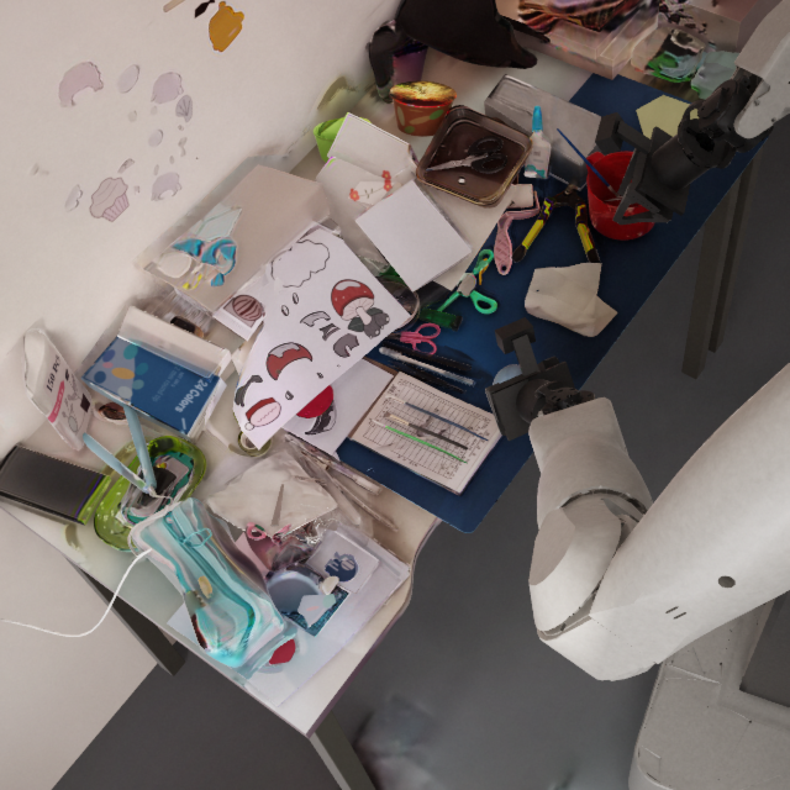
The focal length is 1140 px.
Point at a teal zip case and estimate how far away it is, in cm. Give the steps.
Location: (206, 589)
Edge pixels: (167, 511), (256, 651)
Span in the image = sqrt((256 - 167)^2 + (651 - 511)^2) = 166 px
Real span: about 20.8 cm
Distance = focal length * real span / span in the image = 1140 * 20.8 / 166 = 142.8 cm
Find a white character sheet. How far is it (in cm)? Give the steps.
Location: (293, 370)
Edge pixels: (238, 379), (365, 267)
Span in the image = sqrt((365 - 238)^2 + (379 - 267)^2) = 169 px
Real span: about 24.3 cm
Distance = focal length * real span / span in the image = 1140 * 24.3 / 169 = 163.9 cm
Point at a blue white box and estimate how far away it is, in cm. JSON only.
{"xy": [190, 347], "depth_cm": 160.0}
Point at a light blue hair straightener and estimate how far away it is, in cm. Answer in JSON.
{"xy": [151, 479], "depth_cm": 149.9}
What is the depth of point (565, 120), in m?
1.724
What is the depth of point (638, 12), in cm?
187.6
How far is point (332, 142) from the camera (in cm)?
178.5
